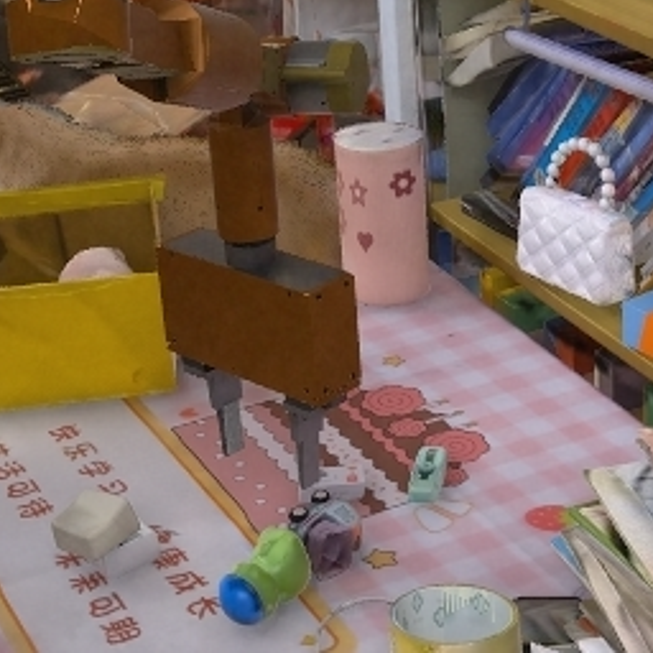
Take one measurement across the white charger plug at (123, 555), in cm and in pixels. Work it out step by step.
Actual size ≈ 4.8 cm
Opposite edges: (102, 571), (155, 533)
Size in the image = √((155 − 102)² + (571 − 533)²) = 65 px
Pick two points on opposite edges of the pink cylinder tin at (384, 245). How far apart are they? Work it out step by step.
Actual size ≈ 13.5 cm
Opposite edges: (380, 170), (388, 305)
Size in the image = √((388 − 380)² + (305 − 170)²) = 135 px
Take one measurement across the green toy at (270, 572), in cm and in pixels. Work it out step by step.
Actual size ≈ 7.2 cm
Opposite edges: (227, 616), (300, 543)
Size in the image = √((300 − 227)² + (616 − 543)²) = 103 px
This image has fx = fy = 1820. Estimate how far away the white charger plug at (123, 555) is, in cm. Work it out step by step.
Distance from the camera = focal length × actual size ÷ size in the image = 1820 × 4.8 ÷ 65 = 134.4 cm
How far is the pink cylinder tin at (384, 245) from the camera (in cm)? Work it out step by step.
Distance from the camera = focal length × actual size ÷ size in the image = 1820 × 13.5 ÷ 135 = 182.0 cm
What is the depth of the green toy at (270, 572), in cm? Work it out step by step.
Distance from the camera = focal length × actual size ÷ size in the image = 1820 × 7.2 ÷ 103 = 127.2 cm
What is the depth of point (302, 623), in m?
1.263
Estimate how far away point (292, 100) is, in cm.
118.4
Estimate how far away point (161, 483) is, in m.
1.458
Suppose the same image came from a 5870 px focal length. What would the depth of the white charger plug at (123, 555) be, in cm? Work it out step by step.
Distance from the camera = focal length × actual size ÷ size in the image = 5870 × 4.8 ÷ 65 = 433.5 cm
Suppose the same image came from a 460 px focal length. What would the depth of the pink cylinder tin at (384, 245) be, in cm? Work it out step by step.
Distance from the camera = focal length × actual size ÷ size in the image = 460 × 13.5 ÷ 135 = 46.0 cm
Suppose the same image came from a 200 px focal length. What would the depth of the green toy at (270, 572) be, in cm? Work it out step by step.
Distance from the camera = focal length × actual size ÷ size in the image = 200 × 7.2 ÷ 103 = 14.0 cm
